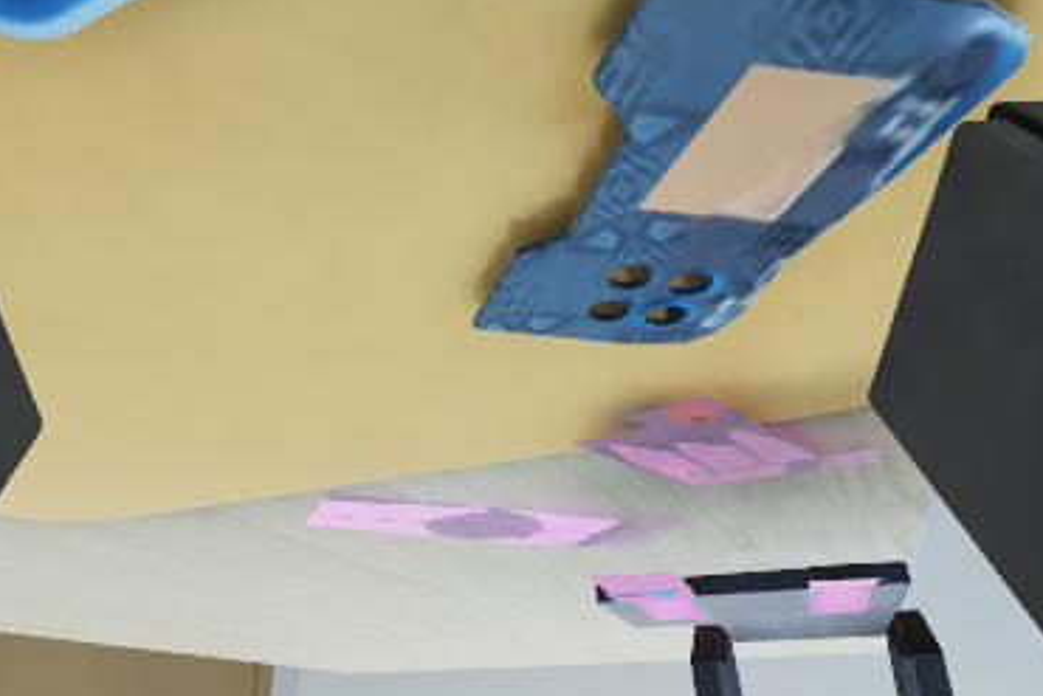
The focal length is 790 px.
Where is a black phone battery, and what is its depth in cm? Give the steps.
Pixel: (866, 590)
Endpoints: (611, 612), (901, 598)
Size in pixels = √((901 − 611)² + (612 − 598)²) = 290 px
True size ≈ 6.5 cm
Depth = focal length × true size / size in pixels = 790 × 6.5 / 290 = 17.7 cm
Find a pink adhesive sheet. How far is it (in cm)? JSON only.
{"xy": [410, 511], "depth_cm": 27.1}
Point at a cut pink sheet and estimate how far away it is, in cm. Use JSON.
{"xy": [734, 457], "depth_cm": 21.6}
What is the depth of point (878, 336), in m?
0.155
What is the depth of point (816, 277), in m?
0.134
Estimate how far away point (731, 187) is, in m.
0.103
